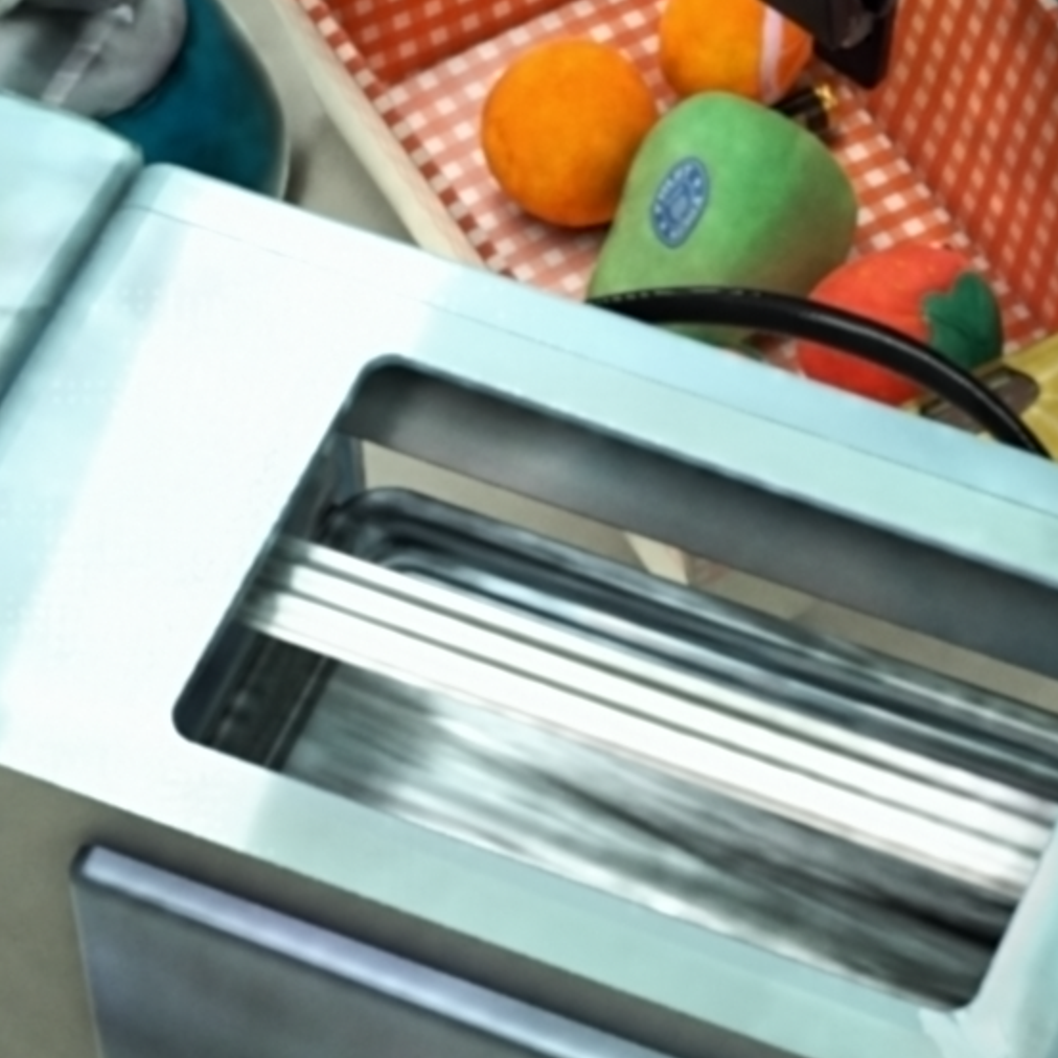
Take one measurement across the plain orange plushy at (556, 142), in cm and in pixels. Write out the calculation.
Physical span ≈ 5.3 cm
Opposite edges: (526, 208), (603, 44)
Apparent span = sqrt((603 - 526)^2 + (208 - 44)^2) = 181 px
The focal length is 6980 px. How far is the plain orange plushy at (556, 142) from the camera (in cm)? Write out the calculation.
Depth = focal length * physical span / apparent span = 6980 * 5.3 / 181 = 204.4 cm
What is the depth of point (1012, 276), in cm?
197.9
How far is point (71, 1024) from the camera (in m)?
1.749
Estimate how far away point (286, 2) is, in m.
1.971
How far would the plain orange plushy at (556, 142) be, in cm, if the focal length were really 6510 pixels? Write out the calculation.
Depth = focal length * physical span / apparent span = 6510 * 5.3 / 181 = 190.6 cm
